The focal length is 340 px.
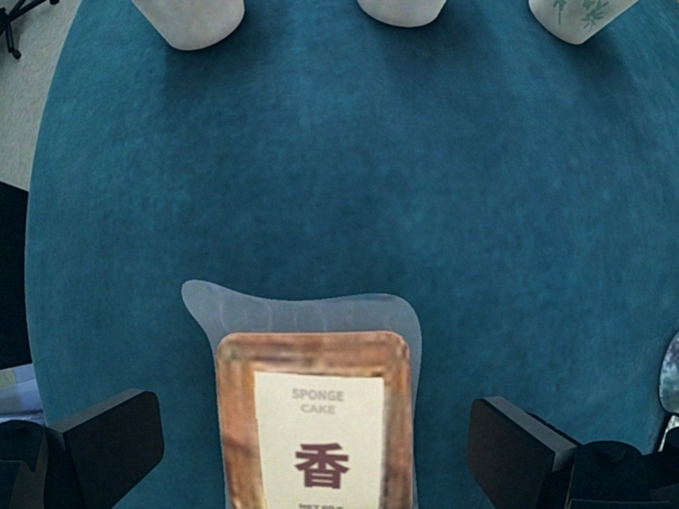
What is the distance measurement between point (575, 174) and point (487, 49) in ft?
0.297

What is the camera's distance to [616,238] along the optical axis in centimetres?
15.4

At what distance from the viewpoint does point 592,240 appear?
15.3 cm

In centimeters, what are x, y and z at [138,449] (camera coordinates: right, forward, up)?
(-5.0, 6.4, -4.9)

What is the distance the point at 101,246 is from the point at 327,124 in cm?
13.3

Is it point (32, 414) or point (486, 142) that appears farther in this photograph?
point (32, 414)

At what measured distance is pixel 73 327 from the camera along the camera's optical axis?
0.468 ft

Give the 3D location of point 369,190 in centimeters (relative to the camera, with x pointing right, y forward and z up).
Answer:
(1.4, 15.3, 2.9)

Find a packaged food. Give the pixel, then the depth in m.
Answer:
[336, 404], 0.108 m

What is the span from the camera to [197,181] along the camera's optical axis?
0.498 feet

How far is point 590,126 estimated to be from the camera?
0.161m

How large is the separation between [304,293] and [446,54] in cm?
15.2

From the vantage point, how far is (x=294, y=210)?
5.95 inches

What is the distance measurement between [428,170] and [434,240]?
0.034m

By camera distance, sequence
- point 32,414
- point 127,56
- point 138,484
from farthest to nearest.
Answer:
point 32,414
point 127,56
point 138,484

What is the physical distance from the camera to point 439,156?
0.510ft

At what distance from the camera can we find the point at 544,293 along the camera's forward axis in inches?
5.90
